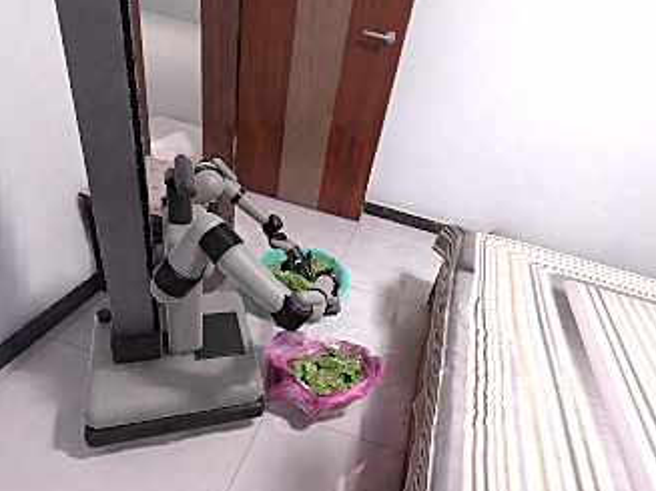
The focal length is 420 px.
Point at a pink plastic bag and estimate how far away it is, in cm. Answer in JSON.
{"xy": [283, 363], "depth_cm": 140.3}
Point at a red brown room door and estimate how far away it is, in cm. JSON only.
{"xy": [317, 5], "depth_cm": 202.5}
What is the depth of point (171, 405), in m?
1.171
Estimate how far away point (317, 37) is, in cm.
210.0
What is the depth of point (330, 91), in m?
2.227
